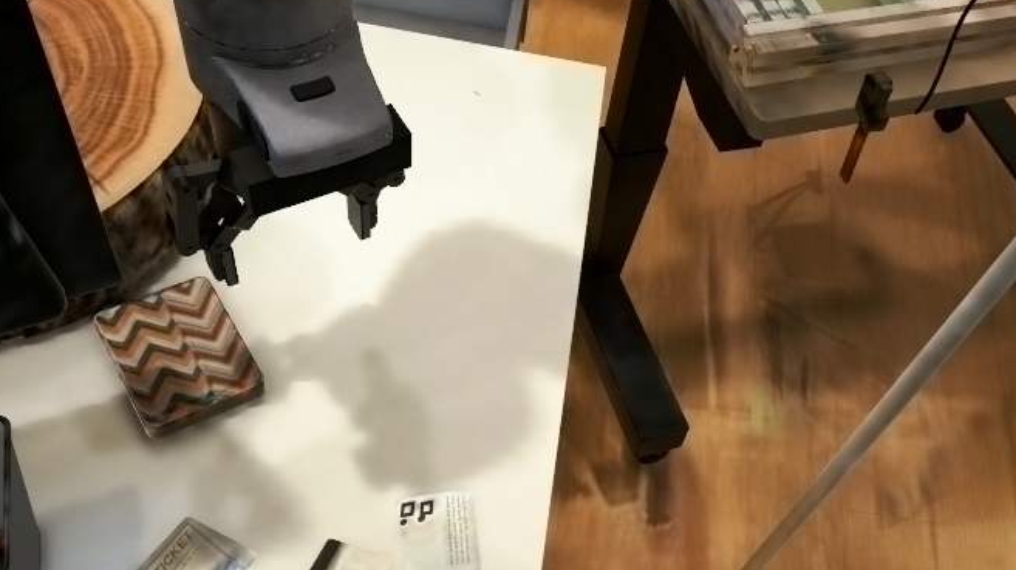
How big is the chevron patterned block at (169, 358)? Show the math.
Real size ≈ 8.0 cm
Edges: (122, 382), (235, 327)
Size in the image = √((235 − 122)² + (382 − 327)²) = 126 px
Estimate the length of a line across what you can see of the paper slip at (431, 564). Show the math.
Real size ≈ 4.7 cm
Edges: (405, 568), (480, 559)
Size in the image = √((480 − 405)² + (568 − 559)²) = 76 px
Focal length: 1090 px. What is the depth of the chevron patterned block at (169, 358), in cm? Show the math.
Distance = focal length × real size ÷ size in the image = 1090 × 8.0 ÷ 126 = 69.2 cm
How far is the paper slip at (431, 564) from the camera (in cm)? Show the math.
Distance = focal length × real size ÷ size in the image = 1090 × 4.7 ÷ 76 = 67.4 cm
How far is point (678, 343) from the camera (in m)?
1.75
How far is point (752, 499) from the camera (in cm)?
160.4
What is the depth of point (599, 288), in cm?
160.1
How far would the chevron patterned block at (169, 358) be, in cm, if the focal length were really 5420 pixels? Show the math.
Distance = focal length × real size ÷ size in the image = 5420 × 8.0 ÷ 126 = 344.1 cm
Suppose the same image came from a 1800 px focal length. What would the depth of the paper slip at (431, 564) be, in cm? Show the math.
Distance = focal length × real size ÷ size in the image = 1800 × 4.7 ÷ 76 = 111.3 cm
